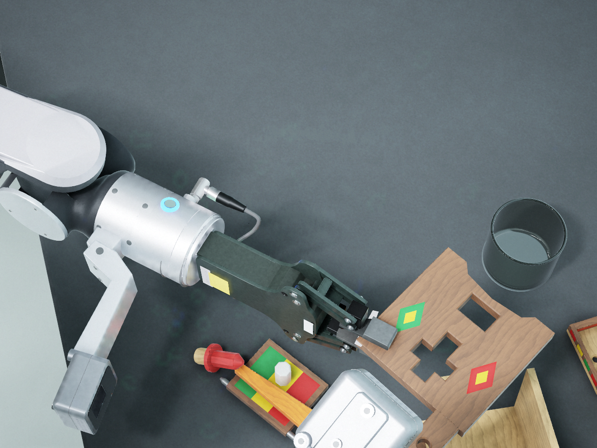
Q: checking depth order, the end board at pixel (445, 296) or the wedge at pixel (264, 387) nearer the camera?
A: Looks like the end board.
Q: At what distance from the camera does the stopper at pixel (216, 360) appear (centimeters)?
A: I'd say 94.2 cm.
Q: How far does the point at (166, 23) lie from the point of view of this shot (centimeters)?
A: 113.3 cm from the camera.
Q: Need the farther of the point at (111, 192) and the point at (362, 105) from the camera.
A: It's the point at (362, 105).
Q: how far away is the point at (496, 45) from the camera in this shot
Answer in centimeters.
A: 112.3 cm from the camera.
